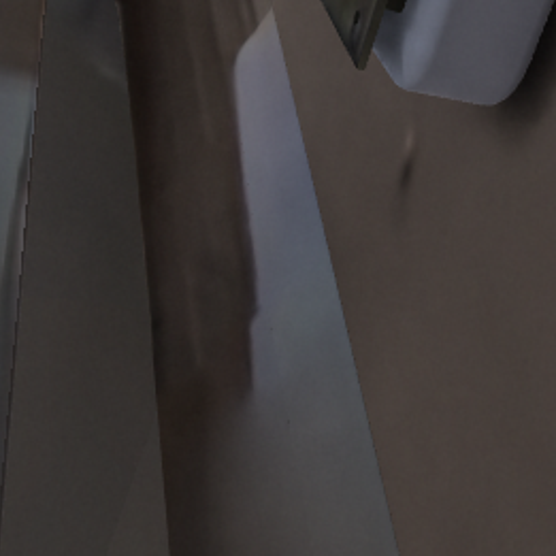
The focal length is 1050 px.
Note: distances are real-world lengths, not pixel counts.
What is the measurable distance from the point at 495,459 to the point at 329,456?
7.2 centimetres

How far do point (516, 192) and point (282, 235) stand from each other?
0.126m

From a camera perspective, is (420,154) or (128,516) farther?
(128,516)

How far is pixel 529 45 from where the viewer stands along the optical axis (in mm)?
169

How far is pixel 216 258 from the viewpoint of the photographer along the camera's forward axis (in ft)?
1.053

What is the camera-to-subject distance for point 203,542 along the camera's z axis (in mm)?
260

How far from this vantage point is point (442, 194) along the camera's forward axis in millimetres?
207

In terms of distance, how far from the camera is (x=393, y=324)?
0.733 feet

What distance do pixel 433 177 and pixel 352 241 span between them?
4.6 cm

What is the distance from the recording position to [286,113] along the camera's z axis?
32.1cm

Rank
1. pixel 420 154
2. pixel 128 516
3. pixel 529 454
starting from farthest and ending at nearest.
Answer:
pixel 128 516 → pixel 420 154 → pixel 529 454

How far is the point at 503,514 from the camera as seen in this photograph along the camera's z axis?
170 mm

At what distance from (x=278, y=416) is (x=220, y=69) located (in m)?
0.154

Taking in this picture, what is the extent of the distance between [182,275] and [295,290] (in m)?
0.061

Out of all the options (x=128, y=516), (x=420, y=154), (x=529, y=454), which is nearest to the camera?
(x=529, y=454)

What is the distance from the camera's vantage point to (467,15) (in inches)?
6.48

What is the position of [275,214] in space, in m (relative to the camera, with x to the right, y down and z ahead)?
(0.000, -0.019, 0.304)

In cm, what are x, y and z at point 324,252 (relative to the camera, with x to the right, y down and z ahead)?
(1.2, -0.7, 27.2)

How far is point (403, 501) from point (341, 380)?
0.044m

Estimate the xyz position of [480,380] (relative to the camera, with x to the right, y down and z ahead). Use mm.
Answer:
(35, 18, 182)

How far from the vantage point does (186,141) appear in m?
0.364
